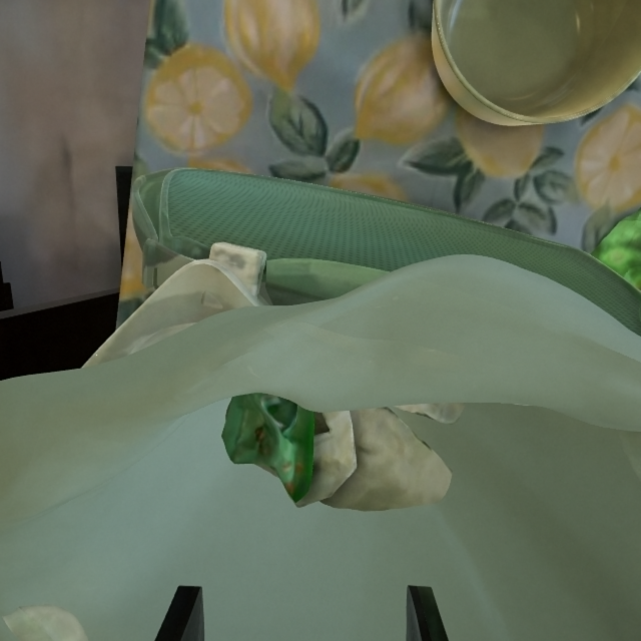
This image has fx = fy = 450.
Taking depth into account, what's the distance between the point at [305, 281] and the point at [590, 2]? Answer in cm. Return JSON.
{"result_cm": 34.7}

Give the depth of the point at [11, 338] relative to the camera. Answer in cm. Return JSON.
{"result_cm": 54.5}

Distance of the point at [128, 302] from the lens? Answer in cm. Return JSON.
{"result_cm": 36.4}

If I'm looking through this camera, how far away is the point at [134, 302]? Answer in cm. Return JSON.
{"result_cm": 36.4}

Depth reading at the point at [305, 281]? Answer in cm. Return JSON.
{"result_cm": 13.0}

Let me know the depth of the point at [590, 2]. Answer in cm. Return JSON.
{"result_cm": 31.9}

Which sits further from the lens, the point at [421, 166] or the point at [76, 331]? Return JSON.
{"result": "point at [76, 331]"}

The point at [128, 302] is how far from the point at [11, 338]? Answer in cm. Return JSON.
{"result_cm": 28.7}

